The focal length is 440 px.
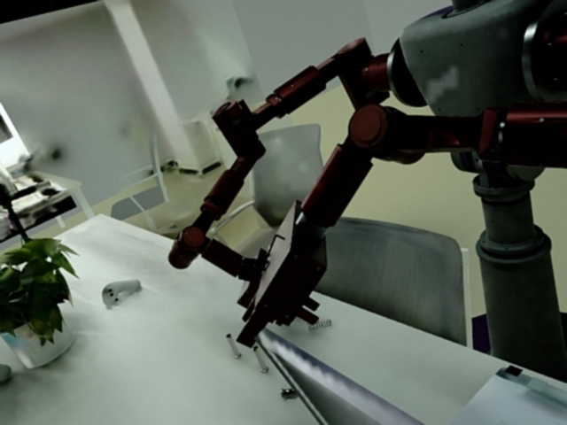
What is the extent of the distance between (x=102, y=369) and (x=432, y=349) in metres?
0.787

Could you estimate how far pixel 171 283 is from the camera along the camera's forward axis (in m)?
1.396

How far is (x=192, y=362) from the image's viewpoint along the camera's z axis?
0.992 m

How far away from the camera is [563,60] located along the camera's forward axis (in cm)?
68.8

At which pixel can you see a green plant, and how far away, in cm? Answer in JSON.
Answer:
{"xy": [44, 320], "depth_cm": 108.8}

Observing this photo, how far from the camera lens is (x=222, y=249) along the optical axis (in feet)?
2.914

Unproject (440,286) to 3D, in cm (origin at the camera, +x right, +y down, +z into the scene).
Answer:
(29.7, 14.0, 82.6)

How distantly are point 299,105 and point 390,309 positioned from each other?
0.558m

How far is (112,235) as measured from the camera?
6.812 ft

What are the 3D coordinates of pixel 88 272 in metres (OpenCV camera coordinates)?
(-0.773, 0.237, 1.732)

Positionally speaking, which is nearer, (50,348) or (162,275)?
(50,348)

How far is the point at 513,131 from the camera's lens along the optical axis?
38.8 centimetres

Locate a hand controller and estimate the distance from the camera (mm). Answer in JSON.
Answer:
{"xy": [108, 298], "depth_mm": 1368}

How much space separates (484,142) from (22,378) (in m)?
1.267

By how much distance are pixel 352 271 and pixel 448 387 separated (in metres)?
0.366

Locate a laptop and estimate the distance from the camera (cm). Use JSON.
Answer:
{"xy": [325, 402], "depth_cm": 29.7}

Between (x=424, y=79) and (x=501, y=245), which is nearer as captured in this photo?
(x=424, y=79)

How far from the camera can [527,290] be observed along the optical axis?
999mm

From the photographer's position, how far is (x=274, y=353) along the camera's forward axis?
12.38 inches

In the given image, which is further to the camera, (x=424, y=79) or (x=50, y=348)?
(x=50, y=348)
